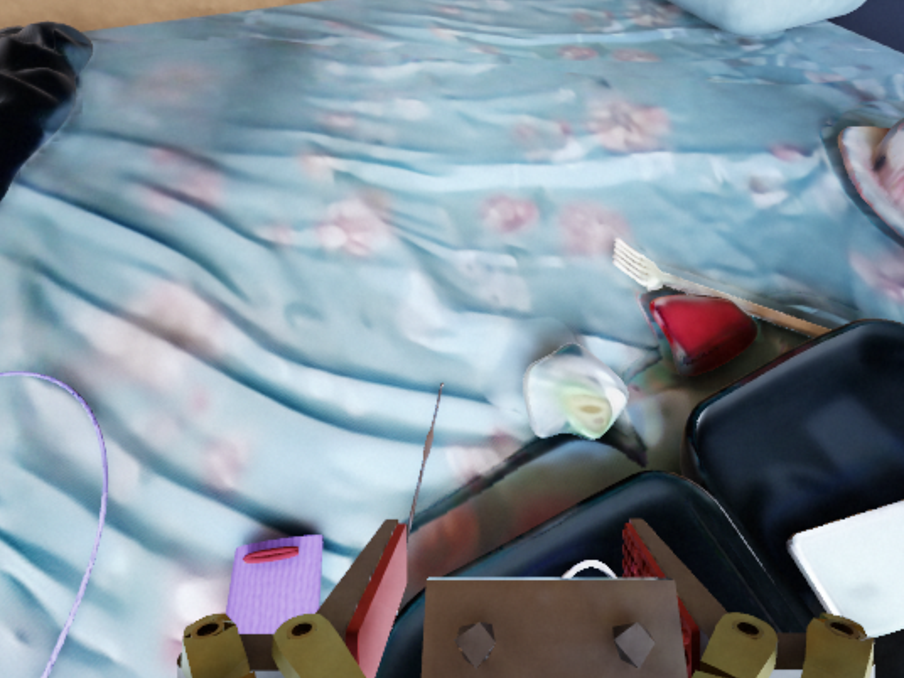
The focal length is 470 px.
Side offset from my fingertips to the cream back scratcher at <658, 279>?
15.8 centimeters right.
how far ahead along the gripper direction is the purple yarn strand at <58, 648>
10.7 centimeters.
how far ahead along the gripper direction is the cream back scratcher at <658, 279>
30.5 centimeters.
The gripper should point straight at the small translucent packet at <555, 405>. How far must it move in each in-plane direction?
4.0 centimeters right, then 1.2 centimeters up.
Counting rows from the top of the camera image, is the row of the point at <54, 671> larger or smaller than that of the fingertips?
Larger.
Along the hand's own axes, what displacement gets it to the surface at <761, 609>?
15.0 centimeters right, then 9.0 centimeters down, then 10.3 centimeters forward.
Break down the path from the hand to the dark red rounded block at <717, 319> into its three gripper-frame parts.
19.6 centimeters right, then 8.0 centimeters up, then 25.8 centimeters forward.
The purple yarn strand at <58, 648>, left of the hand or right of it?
Left.
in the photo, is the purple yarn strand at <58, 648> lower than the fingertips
Yes.
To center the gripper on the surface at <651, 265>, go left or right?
Right.
